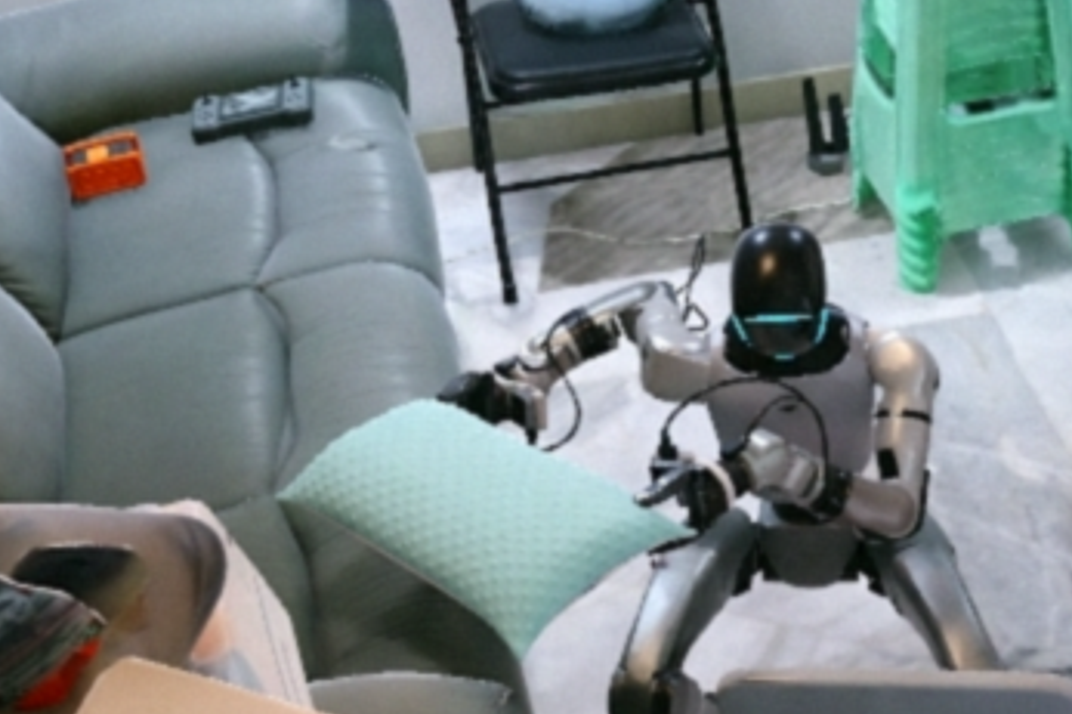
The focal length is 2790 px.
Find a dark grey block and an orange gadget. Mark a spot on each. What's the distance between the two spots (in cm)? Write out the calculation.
Dark grey block: pixel (217, 122), depth ~ 438.6 cm
Orange gadget: pixel (84, 174), depth ~ 426.5 cm
Offset across the image ~ 20.3 cm
Depth offset = 438.6 - 426.5 = 12.1 cm
Total distance = sqrt(offset across the image**2 + depth offset**2) = sqrt(20.3**2 + 12.1**2) = 23.6 cm
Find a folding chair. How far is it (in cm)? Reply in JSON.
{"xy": [505, 35], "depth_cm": 472.0}
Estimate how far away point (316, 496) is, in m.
3.224
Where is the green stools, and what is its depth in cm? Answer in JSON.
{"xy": [1005, 103], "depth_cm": 454.9}
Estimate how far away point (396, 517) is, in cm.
313.2
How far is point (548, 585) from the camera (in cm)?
301.6
